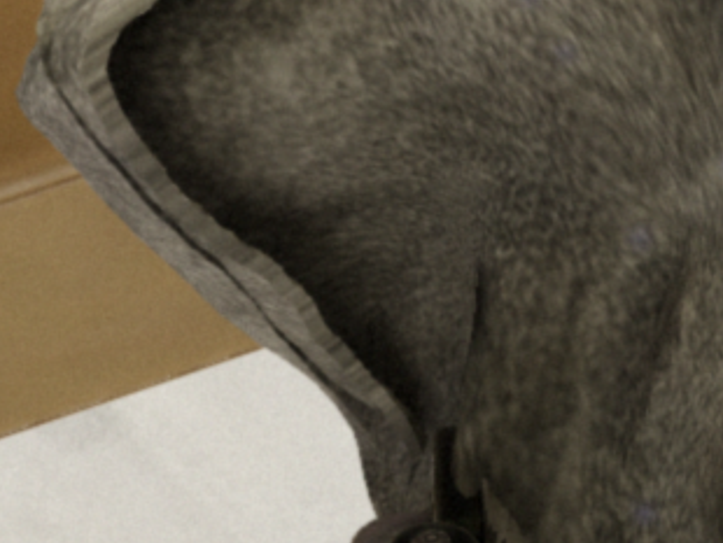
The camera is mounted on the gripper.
Operator: How far is the spot at [127, 378] from where the picture was taken? I need it in cm.
Robot: 35.4 cm
Operator: Camera distance of the spot at [609, 355]? I need it in cm.
Robot: 13.5 cm
Operator: how far away is the spot at [693, 99] from the camera in this shot
I need it in cm.
Robot: 12.8 cm
